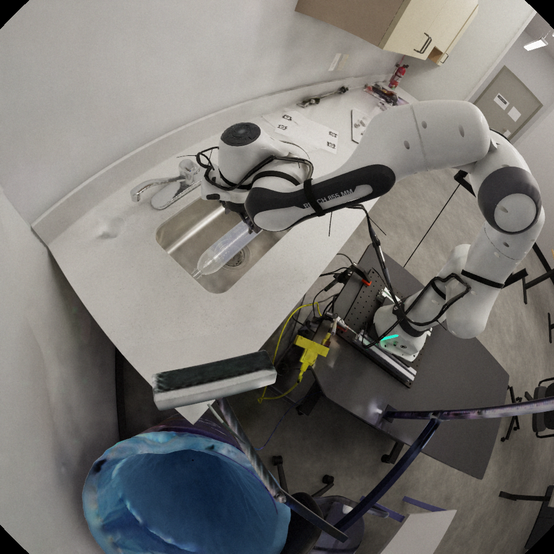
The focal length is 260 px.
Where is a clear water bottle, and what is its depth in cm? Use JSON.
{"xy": [218, 251], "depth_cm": 74.3}
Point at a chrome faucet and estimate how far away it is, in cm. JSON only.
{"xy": [186, 179], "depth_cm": 67.0}
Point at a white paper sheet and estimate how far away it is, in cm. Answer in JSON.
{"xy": [285, 125], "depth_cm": 97.4}
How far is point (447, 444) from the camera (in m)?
0.725
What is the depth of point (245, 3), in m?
0.418
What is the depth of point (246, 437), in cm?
38.1
